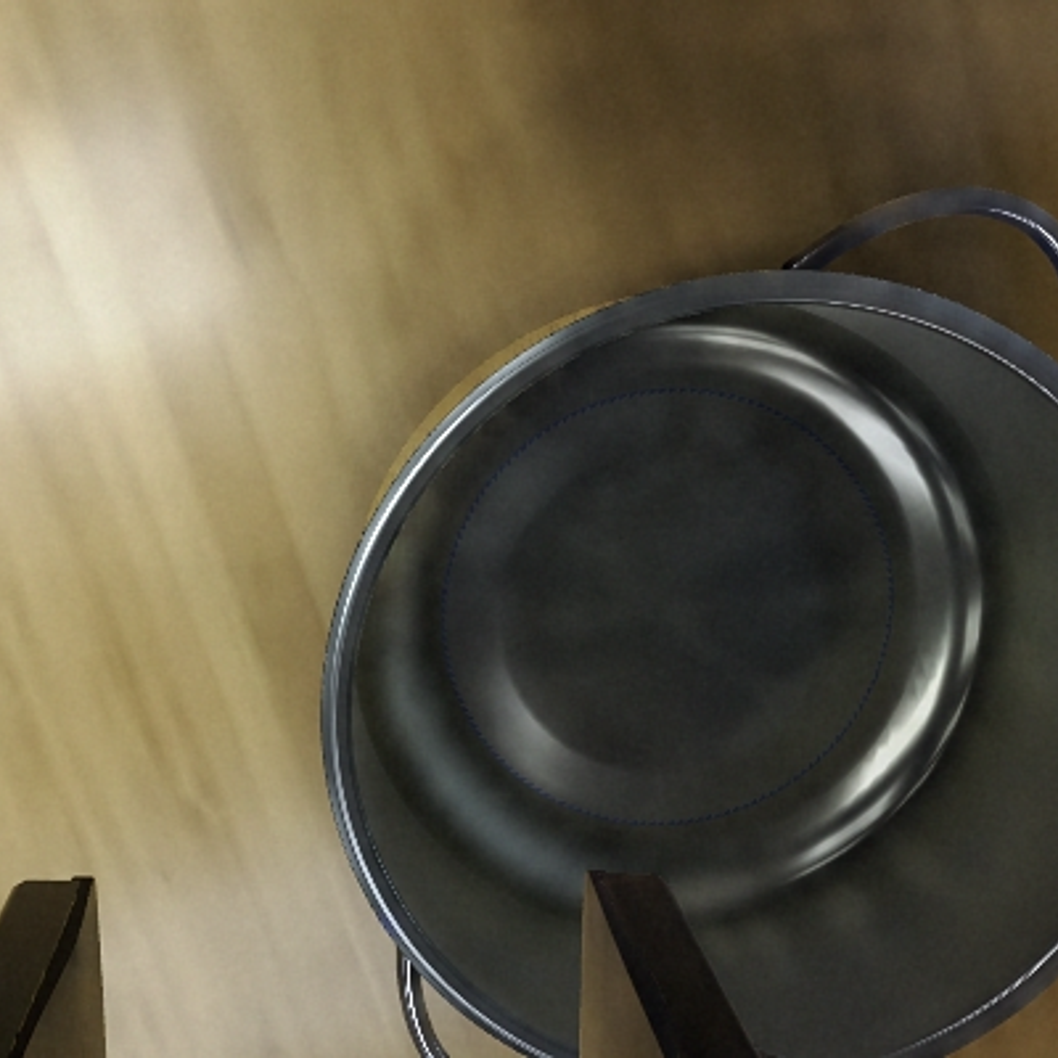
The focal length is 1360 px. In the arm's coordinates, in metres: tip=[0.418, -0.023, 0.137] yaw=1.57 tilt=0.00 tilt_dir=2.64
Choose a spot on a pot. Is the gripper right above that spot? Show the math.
Pot: pixel (773, 546)
Going straight down, the gripper lands at: (340, 722)
Offset right in the image ≈ 0.076 m
Offset up in the image ≈ 0.013 m
Image right, in the arm's axes = (cos(yaw), sin(yaw)) = (cos(1.57), sin(1.57)) = (0.001, 1.000)
Image up, in the arm's axes = (-sin(yaw), cos(yaw)) = (-1.000, 0.001)
Move = offset right · image right + offset up · image up = 0.076 · (0.001, 1.000) + 0.013 · (-1.000, 0.001) = (-0.013, 0.076) m
Goal = tip + move = (0.418, -0.023) + (-0.013, 0.076) = (0.405, 0.053) m
Distance to move = √((-0.013)² + 0.076²) = 0.077 m
Lined up (within 0.02 m)? 0.077 ≥ 0.02, so no
